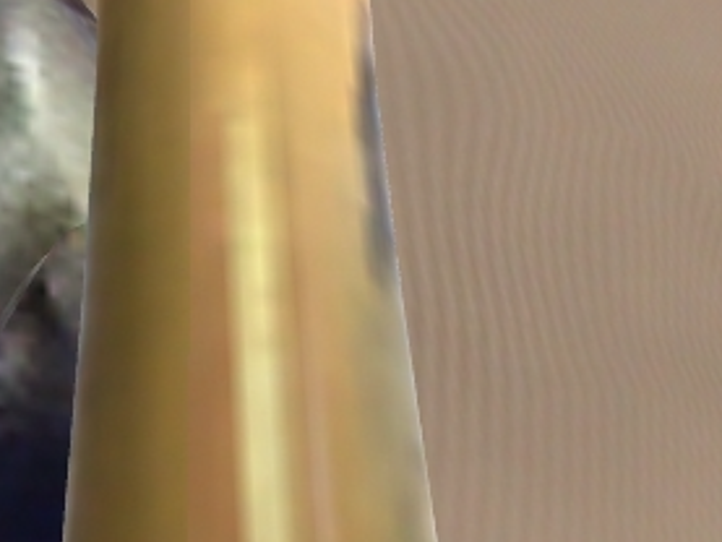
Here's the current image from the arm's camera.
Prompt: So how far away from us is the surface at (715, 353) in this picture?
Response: About 29.7 centimeters from the camera.

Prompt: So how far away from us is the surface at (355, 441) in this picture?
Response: About 9.0 centimeters from the camera.

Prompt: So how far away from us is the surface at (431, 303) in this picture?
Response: About 24.9 centimeters from the camera.

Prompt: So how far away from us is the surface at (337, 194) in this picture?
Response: About 10.2 centimeters from the camera.

